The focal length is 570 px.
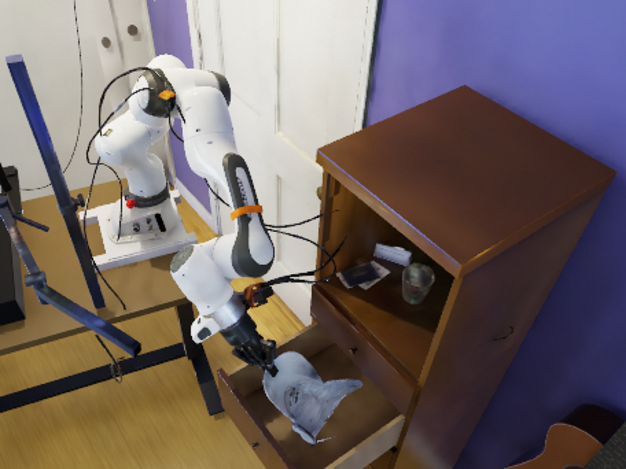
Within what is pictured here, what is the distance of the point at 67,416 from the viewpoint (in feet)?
7.379

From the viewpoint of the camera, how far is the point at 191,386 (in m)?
2.378

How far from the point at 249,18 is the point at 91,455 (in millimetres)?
1716

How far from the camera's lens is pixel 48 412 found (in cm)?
225.7

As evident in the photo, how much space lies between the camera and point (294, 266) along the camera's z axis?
2488mm

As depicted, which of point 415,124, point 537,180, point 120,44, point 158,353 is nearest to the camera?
point 537,180

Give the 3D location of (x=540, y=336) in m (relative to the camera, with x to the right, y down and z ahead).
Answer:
(0.561, 0.255, 1.445)

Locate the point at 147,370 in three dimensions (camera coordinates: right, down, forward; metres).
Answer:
(-0.717, 0.592, 2.420)

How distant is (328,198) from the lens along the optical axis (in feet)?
3.941

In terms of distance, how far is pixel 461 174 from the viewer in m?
1.068

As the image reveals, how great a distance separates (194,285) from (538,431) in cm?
106.6

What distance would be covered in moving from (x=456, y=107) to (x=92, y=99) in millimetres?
1989

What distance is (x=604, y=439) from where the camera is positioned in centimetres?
124.6

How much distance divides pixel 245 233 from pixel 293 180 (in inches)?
39.75

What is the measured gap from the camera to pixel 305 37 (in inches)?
68.96

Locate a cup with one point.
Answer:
(419,277)

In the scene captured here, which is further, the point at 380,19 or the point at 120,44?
the point at 120,44

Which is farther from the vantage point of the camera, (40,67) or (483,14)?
(40,67)

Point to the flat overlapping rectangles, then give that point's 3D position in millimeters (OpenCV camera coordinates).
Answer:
(360, 276), at (112, 102, 1383)
